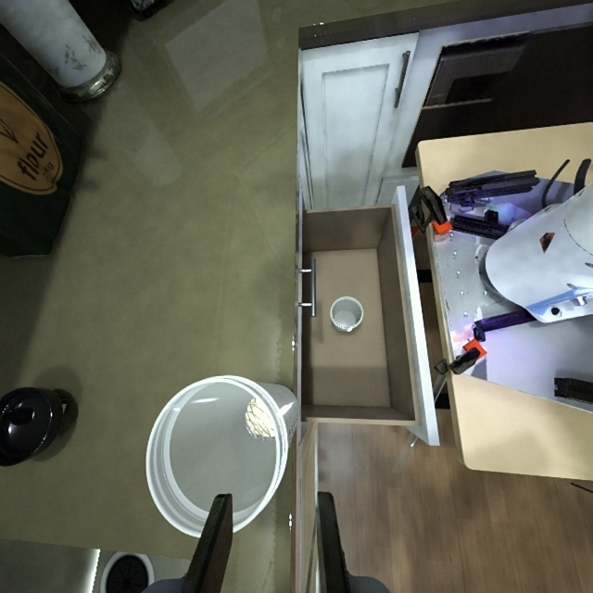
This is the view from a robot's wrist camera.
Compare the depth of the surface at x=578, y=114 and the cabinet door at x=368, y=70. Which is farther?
the surface at x=578, y=114
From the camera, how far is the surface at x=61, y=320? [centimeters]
42.6 centimeters
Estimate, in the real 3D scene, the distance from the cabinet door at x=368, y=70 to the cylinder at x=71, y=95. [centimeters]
72.0 centimeters
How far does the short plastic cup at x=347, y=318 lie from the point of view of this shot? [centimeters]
83.6 centimeters
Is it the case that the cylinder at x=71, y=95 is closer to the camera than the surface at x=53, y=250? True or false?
false
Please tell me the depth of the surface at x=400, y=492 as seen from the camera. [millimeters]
1042 millimeters
